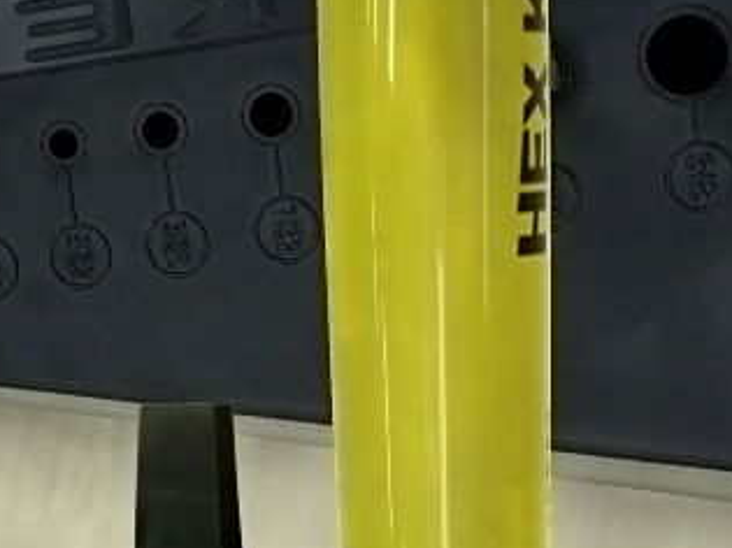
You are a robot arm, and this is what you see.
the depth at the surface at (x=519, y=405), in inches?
I'd estimate 7.6in.
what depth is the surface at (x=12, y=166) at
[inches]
14.0in from the camera.
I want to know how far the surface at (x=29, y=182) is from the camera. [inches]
Around 14.0in.
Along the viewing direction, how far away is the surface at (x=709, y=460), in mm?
About 332mm from the camera.
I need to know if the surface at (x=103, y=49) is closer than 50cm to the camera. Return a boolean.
true
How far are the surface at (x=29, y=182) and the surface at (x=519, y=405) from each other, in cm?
I get 17.7cm.
